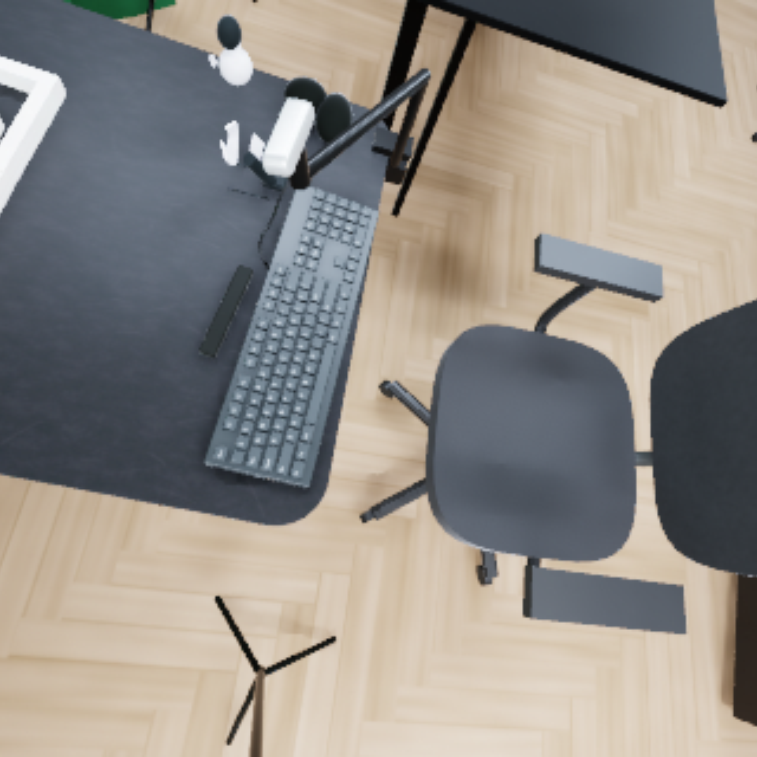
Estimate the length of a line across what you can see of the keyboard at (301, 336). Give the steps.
True size ~ 13.0 cm
Endpoints: (251, 324), (344, 348)
Apparent size = sqrt((344 - 251)**2 + (348 - 324)**2) = 96 px
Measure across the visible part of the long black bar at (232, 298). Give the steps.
True size ~ 13.9 cm
Endpoints: (205, 356), (247, 267)
Apparent size = sqrt((247 - 205)**2 + (356 - 267)**2) = 98 px
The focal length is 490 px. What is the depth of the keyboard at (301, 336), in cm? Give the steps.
Depth = focal length * true size / apparent size = 490 * 13.0 / 96 = 66.4 cm
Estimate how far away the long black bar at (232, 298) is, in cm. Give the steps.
Depth = focal length * true size / apparent size = 490 * 13.9 / 98 = 69.5 cm
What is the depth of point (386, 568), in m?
1.32
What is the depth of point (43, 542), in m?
1.16
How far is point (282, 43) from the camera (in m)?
1.77
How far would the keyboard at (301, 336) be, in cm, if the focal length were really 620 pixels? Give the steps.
Depth = focal length * true size / apparent size = 620 * 13.0 / 96 = 84.0 cm
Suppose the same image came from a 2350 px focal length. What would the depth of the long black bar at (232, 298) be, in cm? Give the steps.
Depth = focal length * true size / apparent size = 2350 * 13.9 / 98 = 333.3 cm
